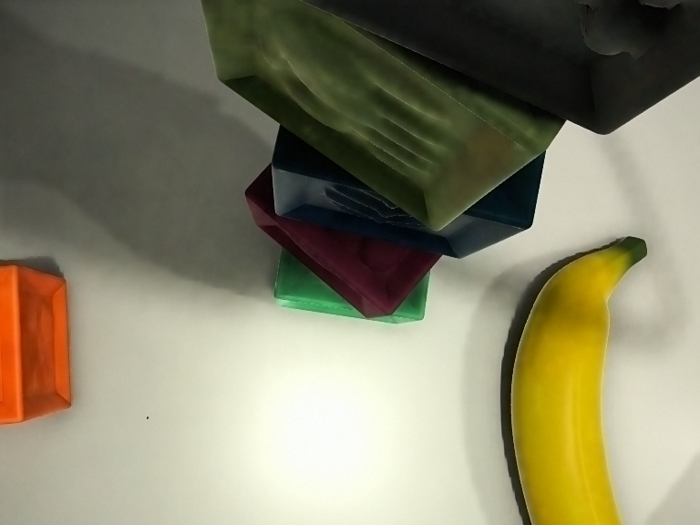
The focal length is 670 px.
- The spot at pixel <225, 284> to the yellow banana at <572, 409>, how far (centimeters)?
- 15.0 centimeters
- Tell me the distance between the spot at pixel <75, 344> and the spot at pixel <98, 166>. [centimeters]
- 7.6 centimeters
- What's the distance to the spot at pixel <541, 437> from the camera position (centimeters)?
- 26.3 centimeters
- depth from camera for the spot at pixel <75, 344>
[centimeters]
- 28.0 centimeters
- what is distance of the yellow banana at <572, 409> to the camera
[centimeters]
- 26.1 centimeters
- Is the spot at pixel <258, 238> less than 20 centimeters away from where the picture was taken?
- no
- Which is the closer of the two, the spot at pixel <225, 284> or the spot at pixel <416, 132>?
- the spot at pixel <416, 132>
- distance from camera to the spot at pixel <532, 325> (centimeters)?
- 27.6 centimeters
